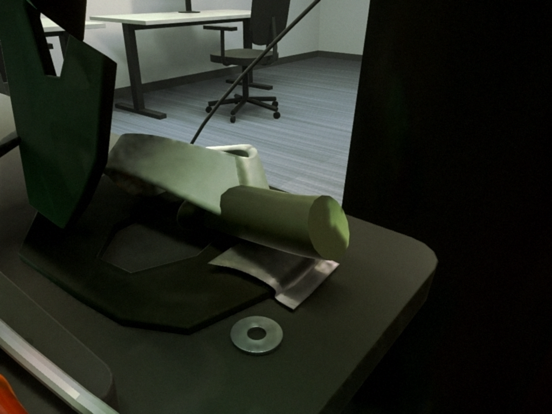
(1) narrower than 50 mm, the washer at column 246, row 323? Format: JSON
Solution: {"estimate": true}
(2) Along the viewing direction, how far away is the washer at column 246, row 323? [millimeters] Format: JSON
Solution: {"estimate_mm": 163}
